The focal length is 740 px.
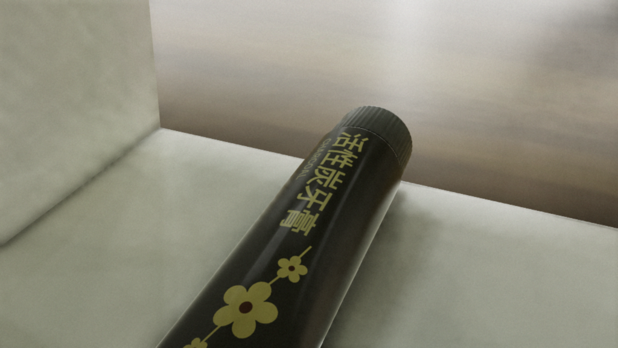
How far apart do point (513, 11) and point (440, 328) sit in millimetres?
320

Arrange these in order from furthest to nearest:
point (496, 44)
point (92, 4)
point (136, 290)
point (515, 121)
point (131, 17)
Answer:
point (496, 44)
point (515, 121)
point (131, 17)
point (92, 4)
point (136, 290)

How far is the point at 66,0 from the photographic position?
0.230m

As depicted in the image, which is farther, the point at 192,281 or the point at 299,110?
the point at 299,110

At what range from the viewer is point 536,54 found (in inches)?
15.97

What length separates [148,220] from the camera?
0.786 feet

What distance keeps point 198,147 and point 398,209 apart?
82mm

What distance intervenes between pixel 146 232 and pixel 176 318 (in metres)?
0.043

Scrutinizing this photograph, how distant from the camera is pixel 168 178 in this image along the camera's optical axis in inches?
10.32

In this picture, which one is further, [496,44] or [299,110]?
[496,44]

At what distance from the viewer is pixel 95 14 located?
0.244m

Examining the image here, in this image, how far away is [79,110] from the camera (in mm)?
248

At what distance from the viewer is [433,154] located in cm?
30.7

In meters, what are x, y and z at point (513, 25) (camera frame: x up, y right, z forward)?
(0.089, 0.123, 0.446)

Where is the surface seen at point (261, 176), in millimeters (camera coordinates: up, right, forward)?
(-1, -17, 264)

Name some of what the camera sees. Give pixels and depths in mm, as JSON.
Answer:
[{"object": "black toothpaste tube", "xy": [333, 183], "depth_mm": 207}]

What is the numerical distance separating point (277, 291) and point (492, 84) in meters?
0.227

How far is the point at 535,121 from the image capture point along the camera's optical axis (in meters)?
0.336
